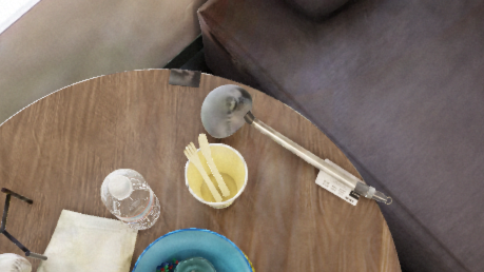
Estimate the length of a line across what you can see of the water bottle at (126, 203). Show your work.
Real size ≈ 6.3 cm
Edge pixels: (115, 215), (147, 183)
Size in the image = √((147 - 115)² + (215 - 183)²) = 45 px
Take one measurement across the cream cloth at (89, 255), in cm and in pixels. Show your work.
Real size ≈ 12.8 cm
Edge pixels: (47, 246), (130, 264)
Size in the image = √((130 - 47)² + (264 - 246)²) = 85 px
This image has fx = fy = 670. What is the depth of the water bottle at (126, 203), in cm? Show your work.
Distance = focal length × real size / size in the image = 670 × 6.3 / 45 = 93.8 cm
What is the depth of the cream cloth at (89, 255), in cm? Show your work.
Distance = focal length × real size / size in the image = 670 × 12.8 / 85 = 100.9 cm
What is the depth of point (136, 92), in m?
1.090
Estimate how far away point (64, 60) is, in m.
1.604
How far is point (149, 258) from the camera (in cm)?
94.9
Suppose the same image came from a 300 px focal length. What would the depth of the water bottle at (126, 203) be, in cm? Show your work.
Distance = focal length × real size / size in the image = 300 × 6.3 / 45 = 42.0 cm
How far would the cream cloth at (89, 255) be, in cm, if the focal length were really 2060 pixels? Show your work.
Distance = focal length × real size / size in the image = 2060 × 12.8 / 85 = 310.2 cm
